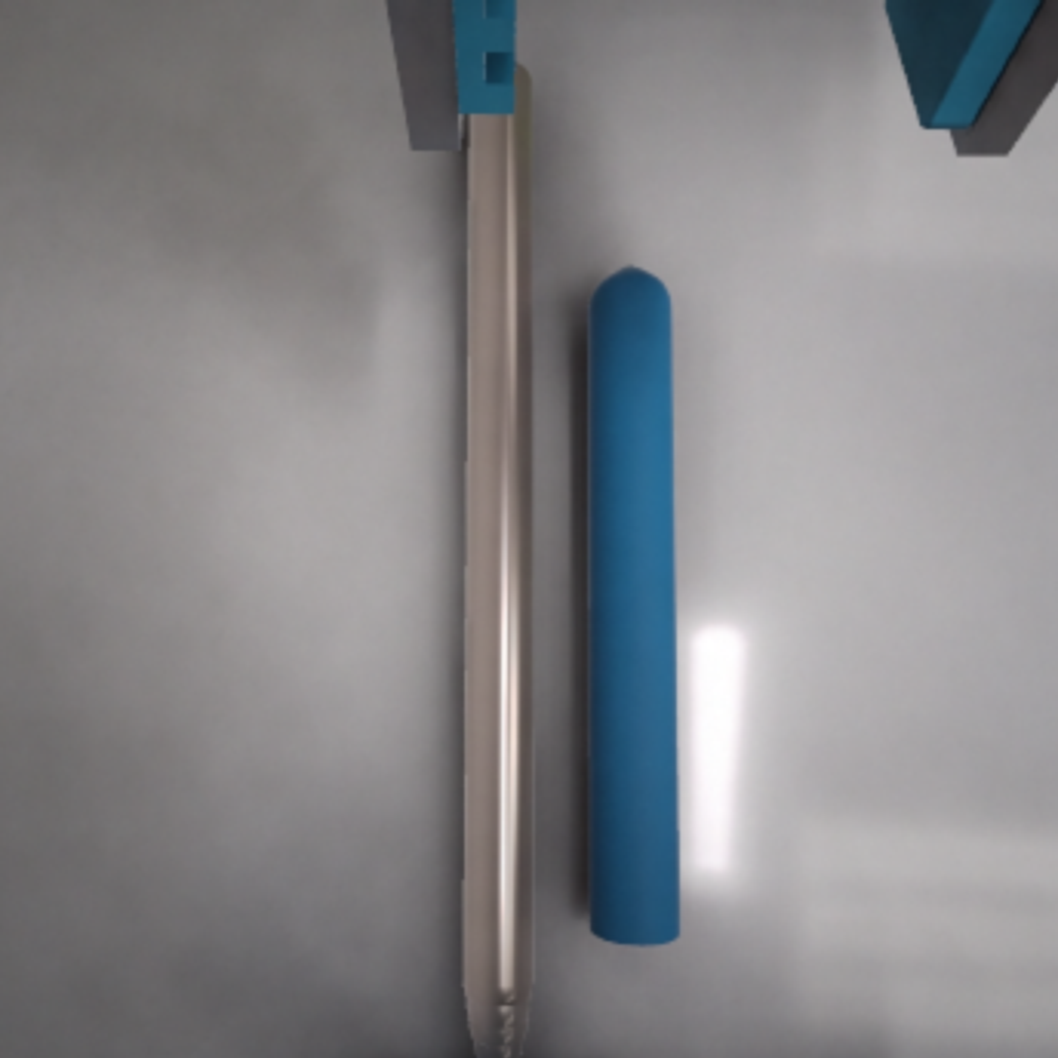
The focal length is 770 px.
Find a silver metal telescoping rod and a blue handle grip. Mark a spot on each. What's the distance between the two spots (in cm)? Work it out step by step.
Silver metal telescoping rod: at (502, 413), depth ≈ 10.9 cm
Blue handle grip: at (644, 613), depth ≈ 10.3 cm
Gap in the image plane ≈ 3.4 cm
Depth gap = 10.9 - 10.3 = 0.6 cm
Total distance = sqrt(gap in the image plane^2 + depth gap^2) = sqrt(3.4^2 + 0.6^2) = 3.5 cm
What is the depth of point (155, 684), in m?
0.12
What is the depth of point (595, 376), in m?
0.11
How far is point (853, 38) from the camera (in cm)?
12.5
